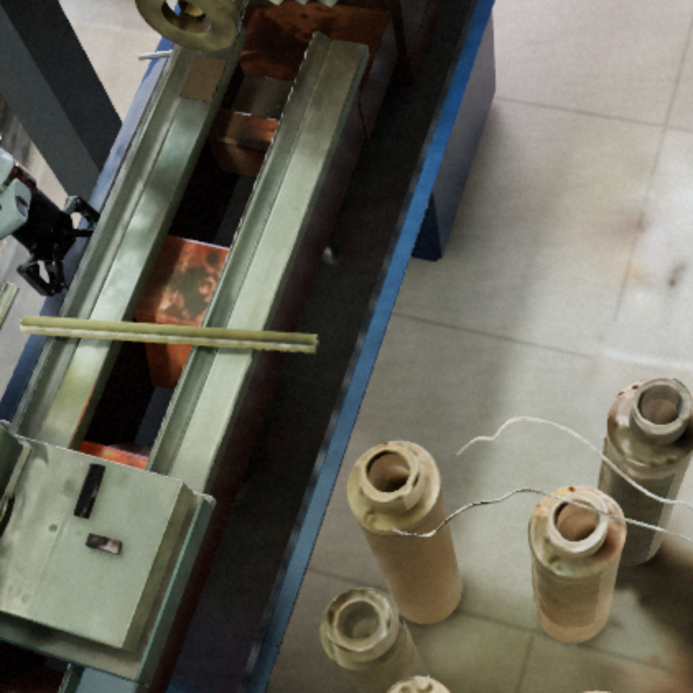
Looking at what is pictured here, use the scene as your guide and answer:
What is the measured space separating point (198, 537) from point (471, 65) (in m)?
0.920

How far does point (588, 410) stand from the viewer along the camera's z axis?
7.267 feet

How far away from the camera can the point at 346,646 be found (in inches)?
60.03

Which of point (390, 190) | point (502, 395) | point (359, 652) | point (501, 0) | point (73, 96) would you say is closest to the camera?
point (359, 652)

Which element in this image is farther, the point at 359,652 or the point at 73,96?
the point at 73,96

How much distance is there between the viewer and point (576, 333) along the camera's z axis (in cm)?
228.4

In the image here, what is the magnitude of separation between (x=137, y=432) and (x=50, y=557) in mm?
410

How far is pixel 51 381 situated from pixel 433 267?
1066 mm

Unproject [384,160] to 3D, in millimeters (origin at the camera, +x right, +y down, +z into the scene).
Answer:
(59, -289, 1900)

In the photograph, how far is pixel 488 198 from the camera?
243.6cm

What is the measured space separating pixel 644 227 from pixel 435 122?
2.159 ft

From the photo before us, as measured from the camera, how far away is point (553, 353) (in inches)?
89.50

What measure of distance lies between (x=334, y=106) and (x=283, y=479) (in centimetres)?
51.6

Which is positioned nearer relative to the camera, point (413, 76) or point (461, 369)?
point (413, 76)

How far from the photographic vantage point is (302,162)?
1577 millimetres

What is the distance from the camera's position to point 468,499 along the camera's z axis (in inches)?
85.62

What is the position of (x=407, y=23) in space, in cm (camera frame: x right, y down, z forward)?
(9.1, -48.0, 183.3)

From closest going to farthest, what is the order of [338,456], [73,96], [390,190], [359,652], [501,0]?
[359,652], [338,456], [390,190], [73,96], [501,0]

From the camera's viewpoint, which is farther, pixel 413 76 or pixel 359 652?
pixel 413 76

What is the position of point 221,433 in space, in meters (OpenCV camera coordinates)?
(-0.148, 0.103, 1.430)

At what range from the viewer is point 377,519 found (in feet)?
5.165

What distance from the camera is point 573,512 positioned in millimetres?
1588

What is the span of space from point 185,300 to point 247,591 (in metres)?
0.404
